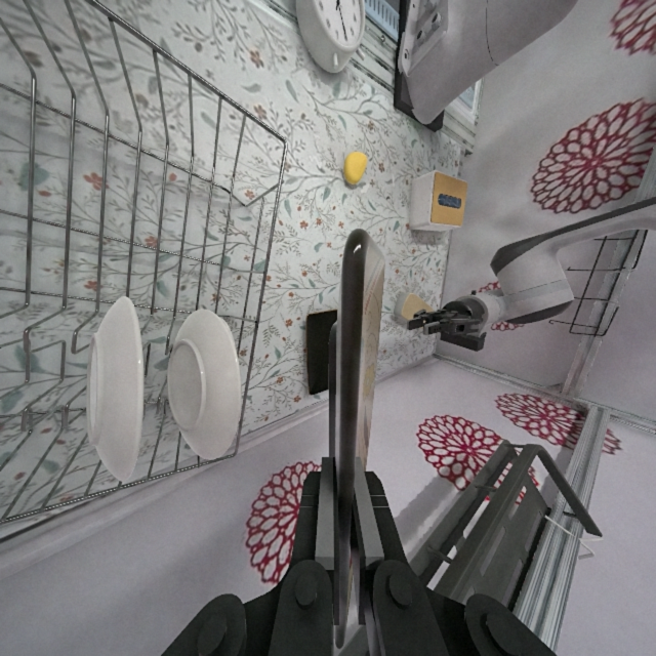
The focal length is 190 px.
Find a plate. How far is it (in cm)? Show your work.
Position in the image: (105, 415)
Edge pixels: (114, 302), (114, 477)
Size in the image = 477 - 302 = 175 px
True size ≈ 16.9 cm
Depth = focal length * true size / size in the image = 190 * 16.9 / 175 = 18.3 cm
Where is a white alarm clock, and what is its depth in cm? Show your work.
Position in the image: (328, 28)
Edge pixels: (302, 36), (362, 35)
Size in the image = sqrt((362 - 302)^2 + (36 - 35)^2) = 60 px
True size ≈ 10.0 cm
Depth = focal length * true size / size in the image = 190 * 10.0 / 60 = 31.7 cm
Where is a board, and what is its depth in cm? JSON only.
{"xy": [354, 395], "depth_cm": 5.2}
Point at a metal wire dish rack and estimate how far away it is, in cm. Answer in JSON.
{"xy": [30, 198], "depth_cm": 19.5}
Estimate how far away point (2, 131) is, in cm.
19.4
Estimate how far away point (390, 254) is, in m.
0.531
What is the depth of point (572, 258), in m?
0.505
